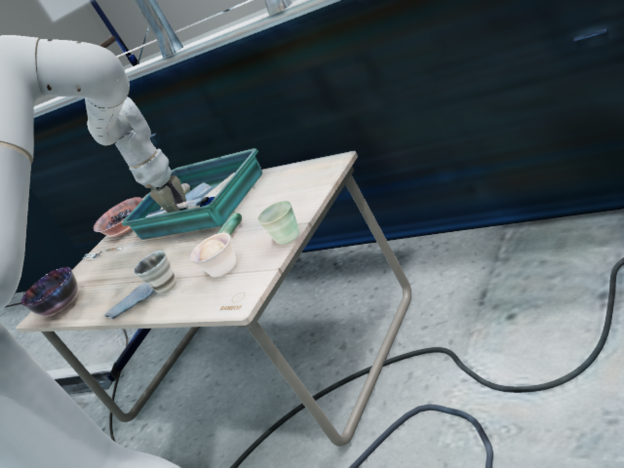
<question>Is the green cup at pixel <280, 213> out past 2.1 meters from the camera? Return a boolean.</question>
<answer>False</answer>
<question>Say how far the striped container at pixel <163, 283> is from the green cup at pixel <280, 213>. (in metres) Round it.</question>
<answer>0.3 meters</answer>
<question>Next: depth of the dark purple bowl at pixel <38, 295> minus depth of pixel <53, 398>. (in metres) Round it.</question>
<answer>0.5 meters</answer>
<question>I'd like to know the distance between the dark purple bowl at pixel <38, 295> and pixel <53, 398>. (in metres) Round it.</question>
<answer>0.5 meters</answer>
<question>Does the gap between the lens and the grey cloth at pixel <112, 314> exceed 0.7 meters? Return a boolean.</question>
<answer>True</answer>
<question>Give the depth of the striped container at pixel <163, 283> relative to the camera. (in metres) Round it.</question>
<answer>1.4 meters</answer>
<question>Which is at a greater distance from the camera, pixel <299, 183> or pixel <458, 182>?</question>
<answer>Pixel <458, 182></answer>
